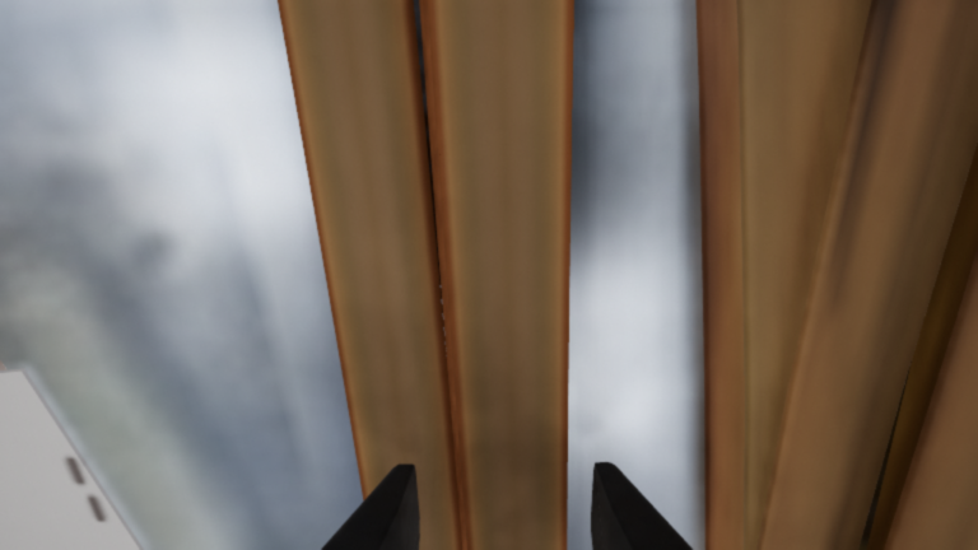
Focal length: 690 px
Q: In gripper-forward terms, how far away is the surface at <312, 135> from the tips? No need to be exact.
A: 1 cm
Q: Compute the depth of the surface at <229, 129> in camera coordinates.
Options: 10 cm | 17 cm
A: 10 cm
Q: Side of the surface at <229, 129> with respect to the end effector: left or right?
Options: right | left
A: left
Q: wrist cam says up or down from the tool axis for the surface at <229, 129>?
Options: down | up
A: up
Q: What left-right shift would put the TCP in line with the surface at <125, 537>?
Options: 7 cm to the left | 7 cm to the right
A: 7 cm to the left
